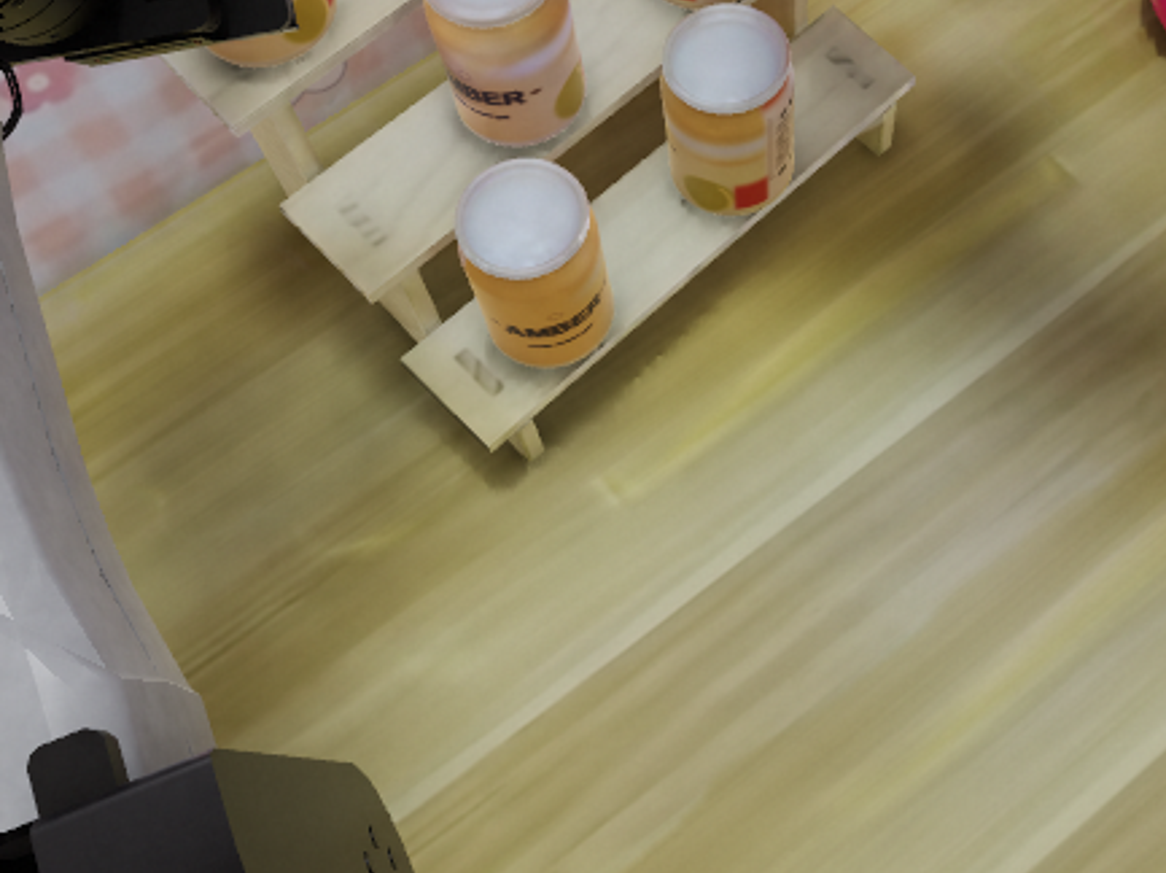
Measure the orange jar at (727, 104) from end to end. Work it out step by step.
True size ~ 10.8 cm
Edge pixels: (727, 3), (727, 214)
Size in pixels = 214 - 3 = 211 px
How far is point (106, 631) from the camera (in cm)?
22.7
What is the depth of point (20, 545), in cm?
22.1
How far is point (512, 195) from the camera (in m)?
0.645
